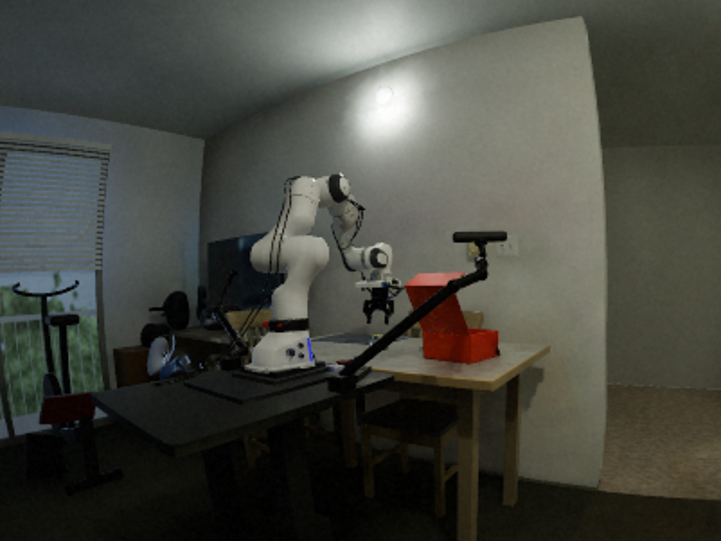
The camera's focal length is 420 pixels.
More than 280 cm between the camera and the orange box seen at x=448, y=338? Nope.
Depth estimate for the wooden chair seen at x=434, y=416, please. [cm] 181
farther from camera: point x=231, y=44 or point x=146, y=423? point x=231, y=44
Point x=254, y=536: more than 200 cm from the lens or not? Nope.
